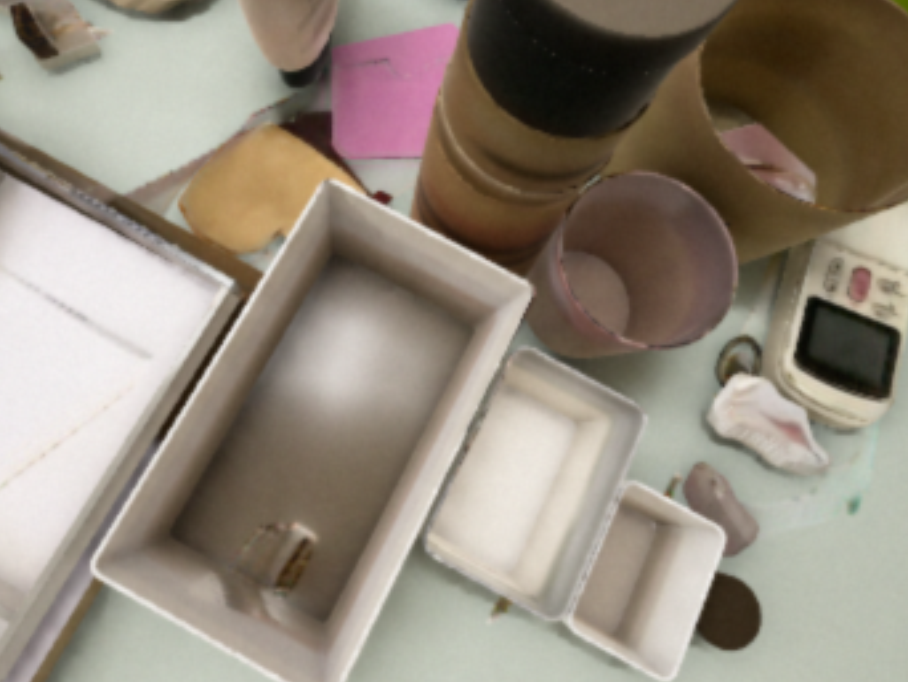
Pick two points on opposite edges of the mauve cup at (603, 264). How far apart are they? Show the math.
Actual size ≈ 8.7 cm
Opposite edges: (528, 272), (734, 251)
Size in the image = √((734 − 528)² + (272 − 251)²) = 207 px
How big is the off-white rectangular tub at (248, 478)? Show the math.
Actual size ≈ 17.7 cm
Opposite edges: (207, 640), (439, 233)
Size in the image = √((439 − 207)² + (640 − 233)²) = 468 px
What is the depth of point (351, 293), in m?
0.336
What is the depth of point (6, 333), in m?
0.296
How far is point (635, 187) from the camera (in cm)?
28.2
